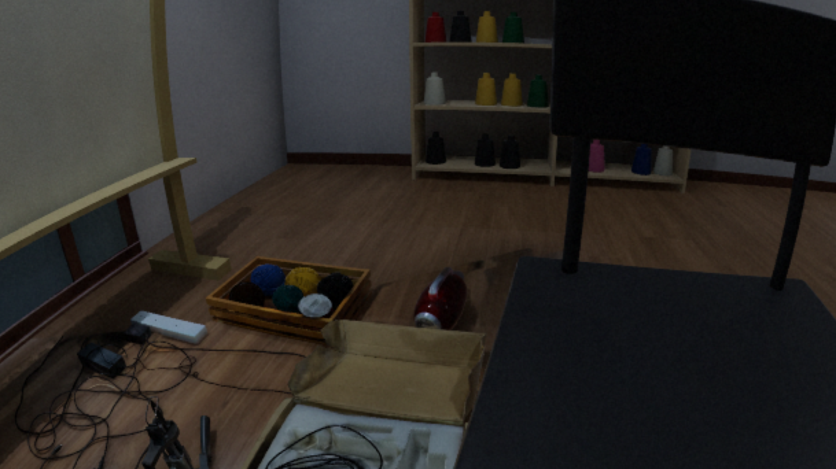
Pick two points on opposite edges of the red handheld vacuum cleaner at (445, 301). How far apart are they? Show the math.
Real size ≈ 11.9 cm
Endpoints: (421, 293), (463, 307)
Size in pixels = sqrt((463 - 421)^2 + (307 - 293)^2) = 44 px
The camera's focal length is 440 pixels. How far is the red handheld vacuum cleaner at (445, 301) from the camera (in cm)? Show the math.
Depth = focal length * real size / size in pixels = 440 * 11.9 / 44 = 119.0 cm
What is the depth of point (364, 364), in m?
1.035
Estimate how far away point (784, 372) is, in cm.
32.7
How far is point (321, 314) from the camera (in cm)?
110.0
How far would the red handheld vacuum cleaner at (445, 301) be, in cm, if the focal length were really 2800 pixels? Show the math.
Depth = focal length * real size / size in pixels = 2800 * 11.9 / 44 = 757.3 cm
